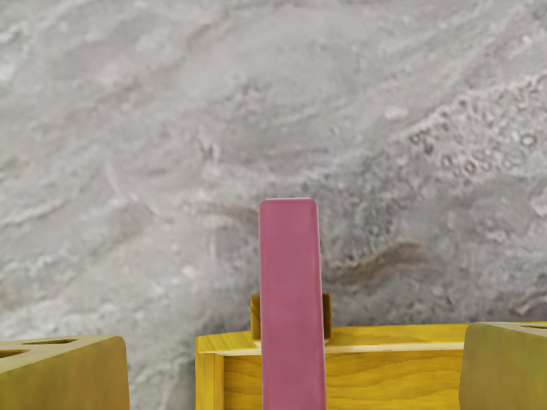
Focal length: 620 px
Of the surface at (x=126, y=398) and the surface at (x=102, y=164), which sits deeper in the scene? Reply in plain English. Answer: Farther: the surface at (x=102, y=164)
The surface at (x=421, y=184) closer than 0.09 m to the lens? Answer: No.
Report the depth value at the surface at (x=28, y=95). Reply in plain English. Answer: The depth is 0.202 m.
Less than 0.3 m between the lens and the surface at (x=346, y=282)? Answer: Yes.
